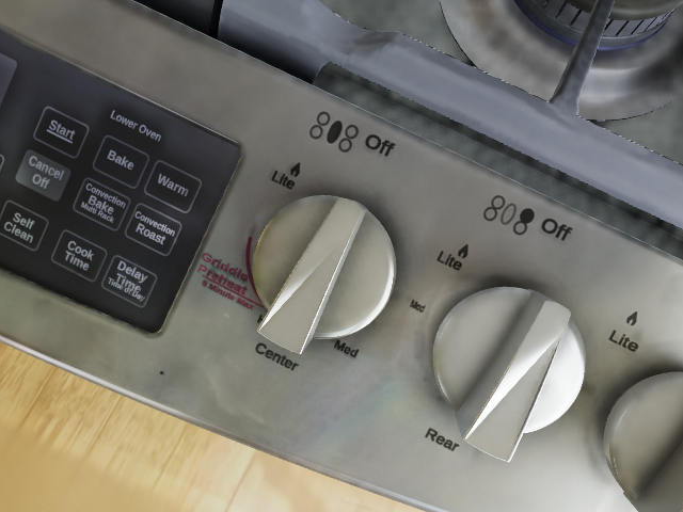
I'm trying to figure out if the range knob at x=511, y=386 or the spot at pixel x=332, y=501 is closer to the camera. Which?
range knob at x=511, y=386
How much deeper does the spot at pixel x=41, y=511 sit in the image than the spot at pixel x=455, y=310, in millimeters? Number only.
811
depth from camera for the spot at pixel x=194, y=235
In millimeters, please. Number only.
222
how far is it the range knob at x=511, y=386 to the spot at pixel x=332, y=501
In millimeters, please. Number only.
963
The spot at pixel x=241, y=156 is how far from the camera, in millimeters? Number only.
214
What's the camera depth reading for the spot at pixel x=339, y=143, in millimeters? Number only.
210
